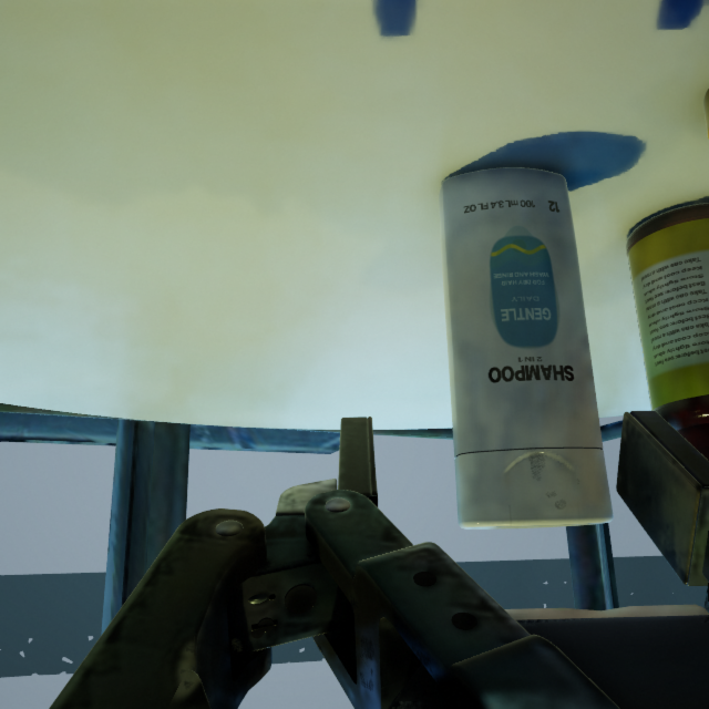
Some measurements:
Operator: At what distance from the camera does the white bottle @ 501,274 appear? Tell me briefly.
Robot: The depth is 22.8 cm.
Operator: Of the spot at pixel 466,105 and the spot at pixel 263,412, which one is farther from the camera? Tell me briefly.
Robot: The spot at pixel 263,412 is further away.
Operator: Need to know the nearer one: the spot at pixel 705,260 or the spot at pixel 99,57. Tell me briefly.
Robot: The spot at pixel 99,57 is nearer the lens.
Operator: Let me check the distance from the white bottle @ 501,274 to the spot at pixel 613,387. Tell me briefly.
Robot: About 36.3 cm, straight-line.
Operator: How far is the spot at pixel 407,155 from me, looking through this camera? Tell me briefly.
Robot: 23.2 cm from the camera.
Operator: What's the range from the camera to the spot at pixel 675,619? Tell me briefly.
Robot: The depth is 9.3 cm.
Operator: Say how far the spot at pixel 675,619 is from the spot at pixel 705,260. Tell me briefly.
Robot: Just about 20.1 cm.
Operator: Is the spot at pixel 613,387 at less than 30 cm from the camera? (yes/no)
Robot: No
